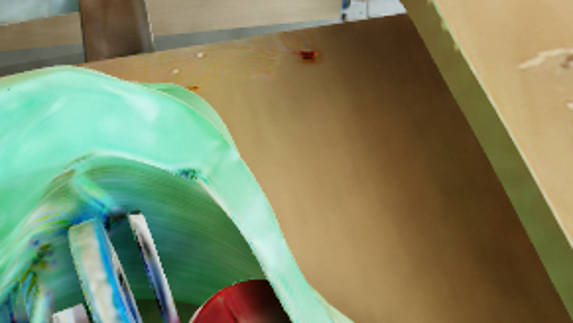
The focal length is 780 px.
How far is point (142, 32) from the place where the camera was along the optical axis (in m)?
0.345

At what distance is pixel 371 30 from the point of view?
33.5 centimetres

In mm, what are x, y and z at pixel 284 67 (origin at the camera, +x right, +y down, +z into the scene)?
(-1, -38, 321)

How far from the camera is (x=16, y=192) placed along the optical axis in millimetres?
197

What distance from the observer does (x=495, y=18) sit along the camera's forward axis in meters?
0.247

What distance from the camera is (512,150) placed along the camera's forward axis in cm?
21.7

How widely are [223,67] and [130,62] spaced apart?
0.039 meters

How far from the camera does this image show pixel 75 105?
190 mm

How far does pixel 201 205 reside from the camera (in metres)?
0.222

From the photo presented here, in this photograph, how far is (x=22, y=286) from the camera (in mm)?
228

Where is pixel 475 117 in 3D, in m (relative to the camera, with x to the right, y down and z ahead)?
(0.056, -0.013, 0.237)

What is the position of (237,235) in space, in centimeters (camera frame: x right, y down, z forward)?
(-1.4, 2.1, 22.1)

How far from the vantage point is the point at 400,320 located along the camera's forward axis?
0.820 feet

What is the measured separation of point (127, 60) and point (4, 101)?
15.4 centimetres
